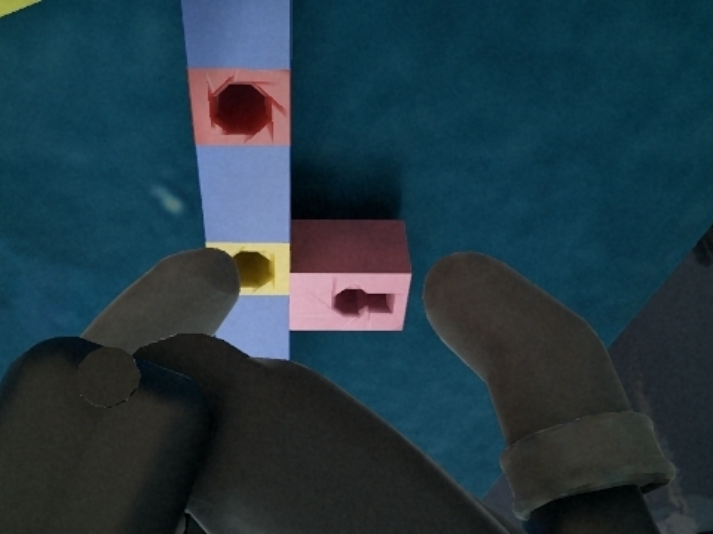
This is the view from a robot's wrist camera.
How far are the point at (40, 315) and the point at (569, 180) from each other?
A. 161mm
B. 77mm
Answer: A.
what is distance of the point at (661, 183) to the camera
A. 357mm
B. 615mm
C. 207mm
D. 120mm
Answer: C.
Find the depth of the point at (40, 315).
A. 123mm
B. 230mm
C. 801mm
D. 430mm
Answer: B.
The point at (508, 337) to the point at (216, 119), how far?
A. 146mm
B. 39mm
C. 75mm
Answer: C.
